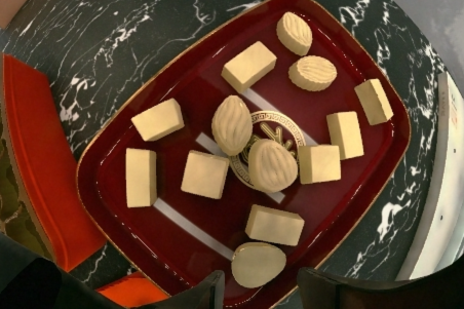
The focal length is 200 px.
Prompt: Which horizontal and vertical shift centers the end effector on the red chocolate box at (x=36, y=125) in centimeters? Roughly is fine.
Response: 16 to the left, 9 up

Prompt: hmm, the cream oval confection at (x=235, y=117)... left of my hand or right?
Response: left

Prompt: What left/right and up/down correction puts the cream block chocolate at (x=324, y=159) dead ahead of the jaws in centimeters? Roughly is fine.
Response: 4 to the right, 5 up

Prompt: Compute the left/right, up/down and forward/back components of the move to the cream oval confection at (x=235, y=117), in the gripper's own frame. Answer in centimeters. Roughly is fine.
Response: 2 to the left, 7 up, 4 forward

